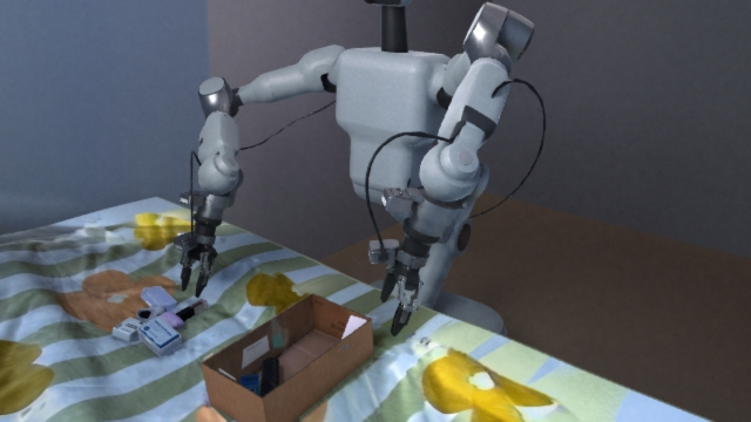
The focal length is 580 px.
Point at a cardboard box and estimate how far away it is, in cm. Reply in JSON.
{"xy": [325, 339], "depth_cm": 135.0}
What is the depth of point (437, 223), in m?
0.938
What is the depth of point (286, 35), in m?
2.467
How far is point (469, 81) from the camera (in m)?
0.990
